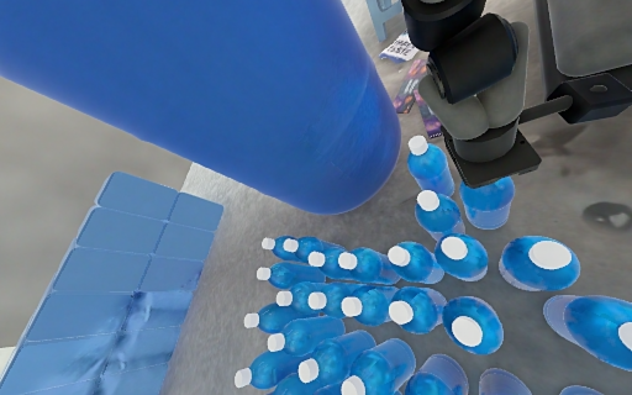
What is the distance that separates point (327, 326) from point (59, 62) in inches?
26.76

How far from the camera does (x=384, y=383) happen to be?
33.7cm

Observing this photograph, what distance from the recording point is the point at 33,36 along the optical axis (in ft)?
0.696

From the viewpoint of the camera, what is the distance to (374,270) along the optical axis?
0.417 m

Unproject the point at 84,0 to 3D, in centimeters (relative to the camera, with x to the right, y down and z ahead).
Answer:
(-23.2, -19.7, 19.9)

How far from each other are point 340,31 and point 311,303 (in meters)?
0.524

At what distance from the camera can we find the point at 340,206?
63.8cm

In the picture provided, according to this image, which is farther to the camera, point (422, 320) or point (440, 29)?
point (422, 320)

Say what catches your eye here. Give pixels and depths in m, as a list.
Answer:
- blue bottle (389, 358): 0.386 m

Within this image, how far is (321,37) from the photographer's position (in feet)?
1.092

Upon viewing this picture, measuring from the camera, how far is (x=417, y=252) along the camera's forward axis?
0.360 metres

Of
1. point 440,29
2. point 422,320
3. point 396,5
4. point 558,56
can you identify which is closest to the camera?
point 440,29

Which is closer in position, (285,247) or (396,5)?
(285,247)

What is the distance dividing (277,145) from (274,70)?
4.91 inches

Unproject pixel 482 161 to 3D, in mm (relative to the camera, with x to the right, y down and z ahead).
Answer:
(198, -43, 237)

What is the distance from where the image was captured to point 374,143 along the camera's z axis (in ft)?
1.695

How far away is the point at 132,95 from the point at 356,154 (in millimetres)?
417

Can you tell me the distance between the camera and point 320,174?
19.11 inches
